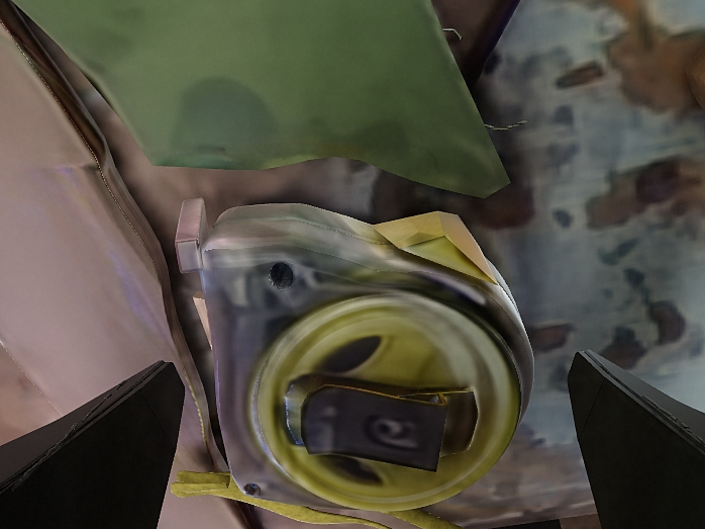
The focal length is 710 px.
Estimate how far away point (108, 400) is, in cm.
12.0
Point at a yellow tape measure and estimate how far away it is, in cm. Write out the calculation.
Location: (426, 402)
Edge pixels: (215, 379), (531, 395)
Span in pixels = sqrt((531 - 215)**2 + (395 - 379)**2) = 316 px
Physical span ~ 6.4 cm
Distance = focal length * physical span / span in pixels = 710 * 6.4 / 316 = 14.4 cm
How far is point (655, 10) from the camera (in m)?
0.135
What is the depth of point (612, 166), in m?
0.150
